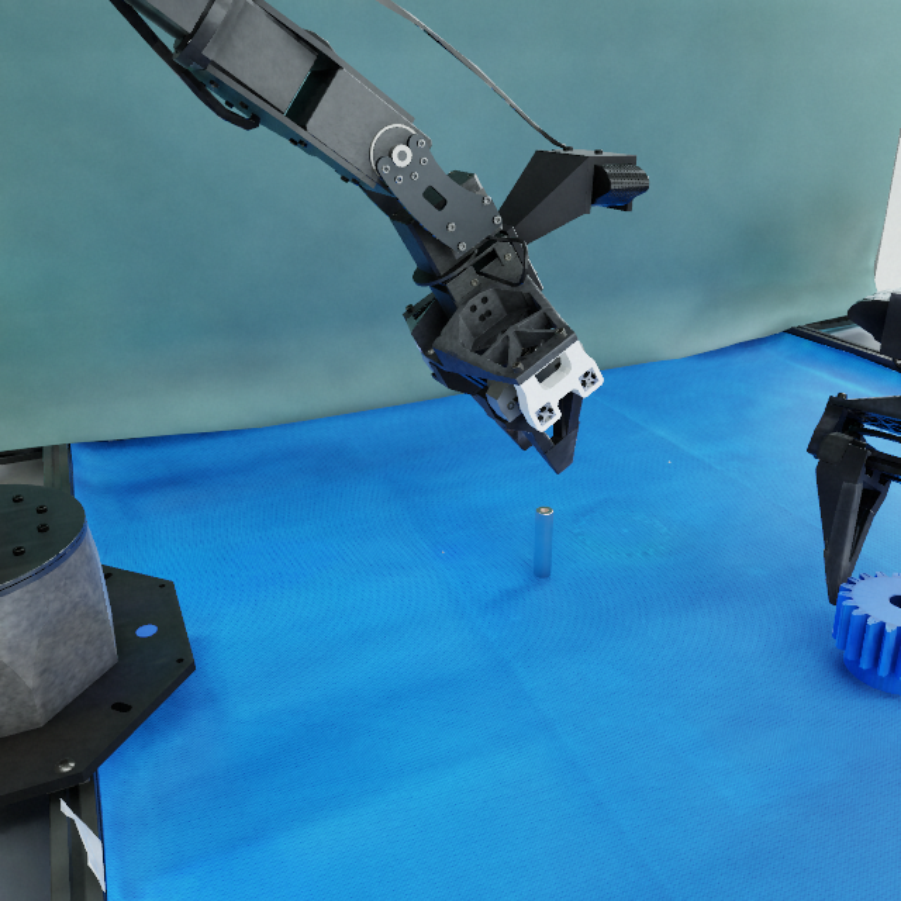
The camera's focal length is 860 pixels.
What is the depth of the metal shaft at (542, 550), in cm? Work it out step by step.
Real span ≈ 5.1 cm
Opposite edges: (542, 578), (544, 506)
Span in pixels = √((544 − 542)² + (578 − 506)²) = 72 px
Depth = focal length × real span ÷ span in pixels = 860 × 5.1 ÷ 72 = 60.9 cm
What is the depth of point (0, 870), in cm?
38.3
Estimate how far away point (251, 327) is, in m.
0.84
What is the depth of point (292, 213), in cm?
82.2
